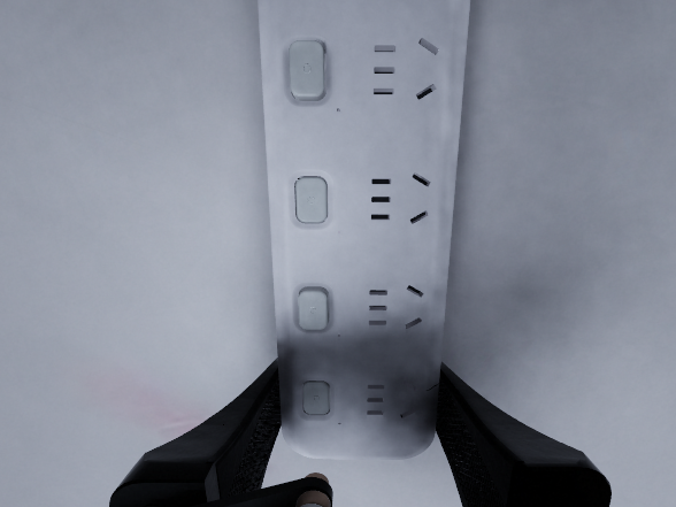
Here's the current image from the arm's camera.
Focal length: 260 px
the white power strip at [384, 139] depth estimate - 8.9 cm
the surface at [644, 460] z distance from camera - 14.6 cm
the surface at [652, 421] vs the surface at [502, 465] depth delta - 7.1 cm
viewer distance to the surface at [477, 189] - 11.8 cm
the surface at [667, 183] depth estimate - 11.2 cm
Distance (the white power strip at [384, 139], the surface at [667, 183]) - 13.8 cm
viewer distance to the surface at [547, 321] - 13.1 cm
